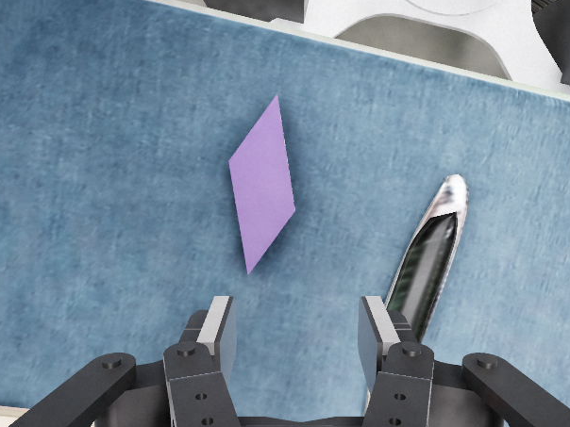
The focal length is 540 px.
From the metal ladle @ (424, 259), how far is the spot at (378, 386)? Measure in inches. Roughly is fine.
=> 5 inches
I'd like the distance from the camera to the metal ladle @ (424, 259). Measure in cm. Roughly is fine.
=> 23 centimeters
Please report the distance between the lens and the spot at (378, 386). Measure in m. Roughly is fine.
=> 0.12 meters
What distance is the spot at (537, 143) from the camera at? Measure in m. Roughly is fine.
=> 0.23 meters
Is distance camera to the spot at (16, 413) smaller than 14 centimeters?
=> No
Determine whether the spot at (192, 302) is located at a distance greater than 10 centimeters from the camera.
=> Yes
